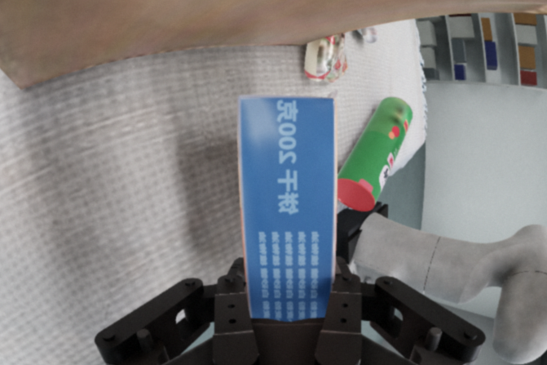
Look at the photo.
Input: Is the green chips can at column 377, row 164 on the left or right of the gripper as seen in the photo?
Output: right
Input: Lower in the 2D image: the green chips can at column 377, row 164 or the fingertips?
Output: the fingertips
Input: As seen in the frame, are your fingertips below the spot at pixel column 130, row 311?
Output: no
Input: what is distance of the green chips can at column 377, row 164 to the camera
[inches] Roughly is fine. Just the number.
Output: 13
